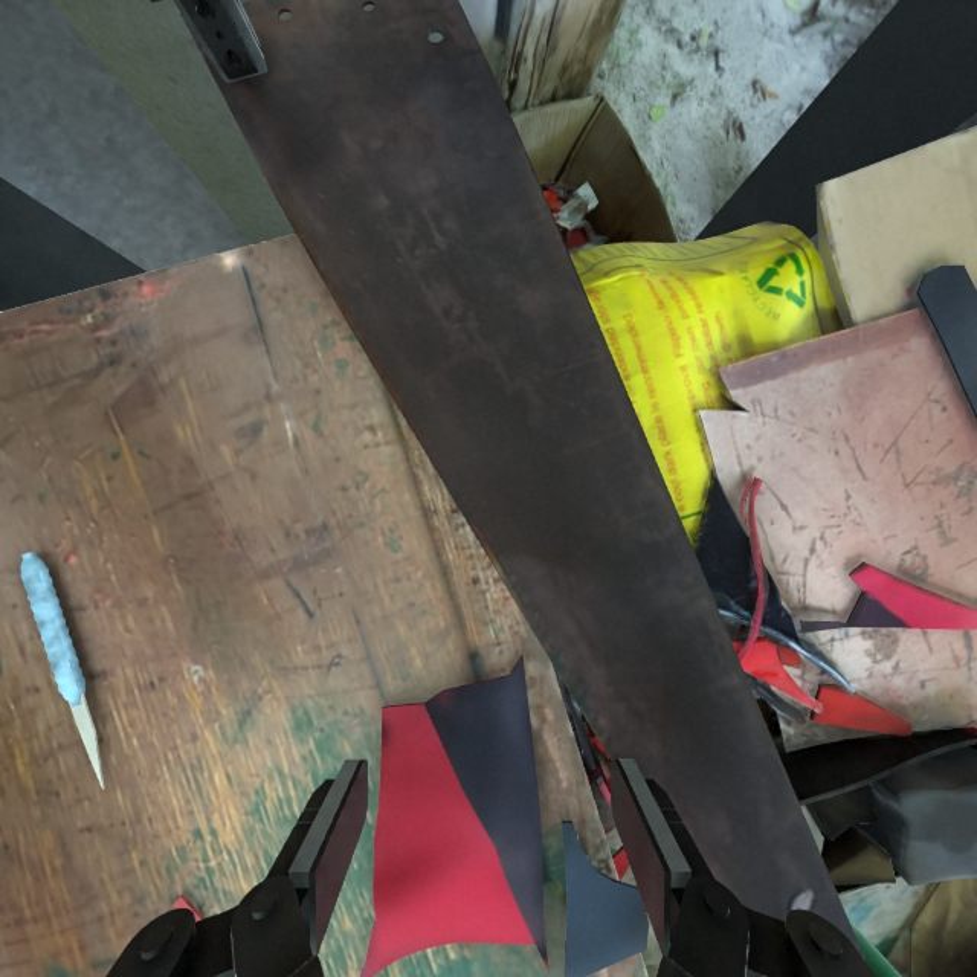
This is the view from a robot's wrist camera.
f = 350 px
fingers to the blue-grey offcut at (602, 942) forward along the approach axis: 3.1 cm.
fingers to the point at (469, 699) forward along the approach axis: 3.5 cm.
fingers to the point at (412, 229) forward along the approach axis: 3.8 cm.
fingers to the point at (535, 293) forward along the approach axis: 3.2 cm.
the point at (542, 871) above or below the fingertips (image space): Below.
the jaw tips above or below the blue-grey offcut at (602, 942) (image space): Above.
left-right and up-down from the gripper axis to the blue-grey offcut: Right by 5.3 cm, then down by 11.0 cm.
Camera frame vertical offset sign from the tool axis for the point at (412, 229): Up.
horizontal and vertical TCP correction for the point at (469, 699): Left by 0.9 cm, then up by 0.3 cm.
